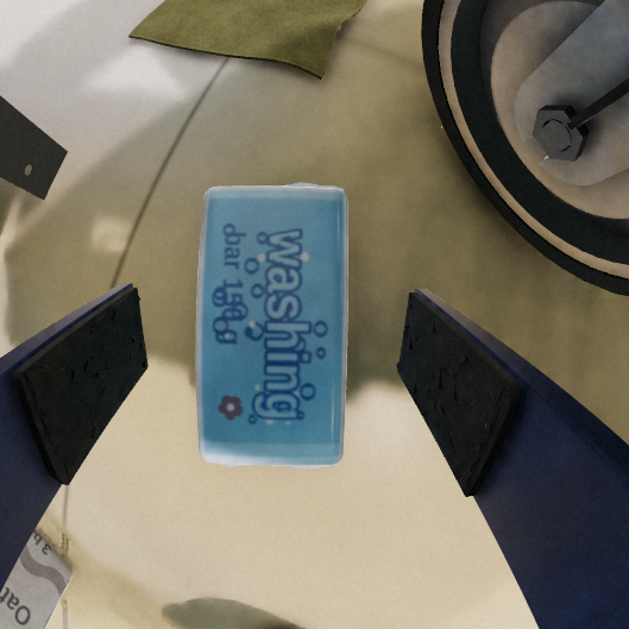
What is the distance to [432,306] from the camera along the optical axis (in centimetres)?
8.0

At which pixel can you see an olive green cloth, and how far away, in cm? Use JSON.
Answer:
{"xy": [209, 19], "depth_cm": 15.9}

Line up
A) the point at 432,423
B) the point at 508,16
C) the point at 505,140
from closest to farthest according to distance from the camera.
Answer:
the point at 432,423
the point at 508,16
the point at 505,140

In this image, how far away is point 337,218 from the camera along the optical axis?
110mm

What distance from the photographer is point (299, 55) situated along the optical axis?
16.4cm

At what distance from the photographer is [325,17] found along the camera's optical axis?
6.56 inches

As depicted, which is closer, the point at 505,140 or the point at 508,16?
the point at 508,16

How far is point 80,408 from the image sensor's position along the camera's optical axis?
0.055 meters

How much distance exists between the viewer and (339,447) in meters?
0.108

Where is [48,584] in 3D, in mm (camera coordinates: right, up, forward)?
(-166, -171, 117)

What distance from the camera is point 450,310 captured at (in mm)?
74

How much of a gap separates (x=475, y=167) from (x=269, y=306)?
0.459 feet

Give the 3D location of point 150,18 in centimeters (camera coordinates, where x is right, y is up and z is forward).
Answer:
(-11.6, 21.2, 15.7)

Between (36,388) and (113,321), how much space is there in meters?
0.032

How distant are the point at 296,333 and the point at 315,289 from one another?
0.015 metres

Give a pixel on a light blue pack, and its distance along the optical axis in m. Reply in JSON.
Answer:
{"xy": [272, 253], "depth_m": 0.108}

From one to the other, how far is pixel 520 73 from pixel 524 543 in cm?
15.4

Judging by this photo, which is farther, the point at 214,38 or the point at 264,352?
the point at 214,38

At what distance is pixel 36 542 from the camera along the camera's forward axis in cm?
13.4
